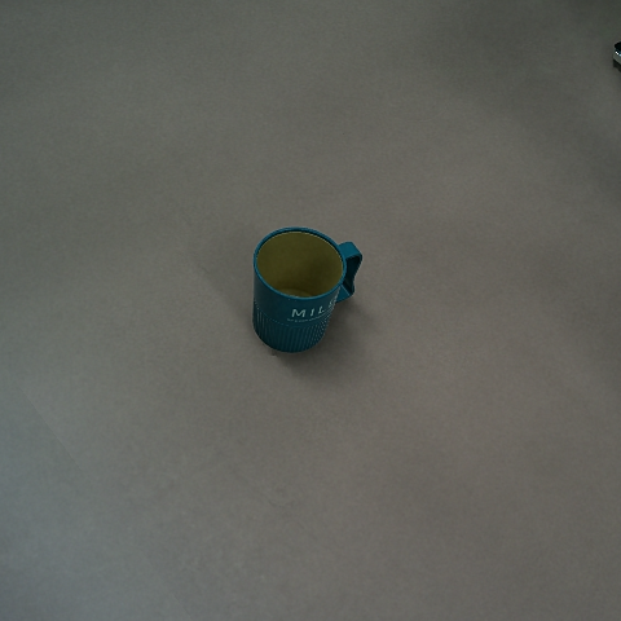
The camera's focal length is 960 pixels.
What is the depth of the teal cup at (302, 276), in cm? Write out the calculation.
Real size ~ 12.0 cm
Endpoints: (284, 351), (314, 230)
Apparent size = sqrt((314 - 284)**2 + (351 - 230)**2) = 125 px
Depth = focal length * real size / apparent size = 960 * 12.0 / 125 = 92.2 cm
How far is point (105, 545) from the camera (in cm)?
78.1
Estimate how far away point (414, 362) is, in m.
0.949
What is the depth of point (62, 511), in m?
0.791
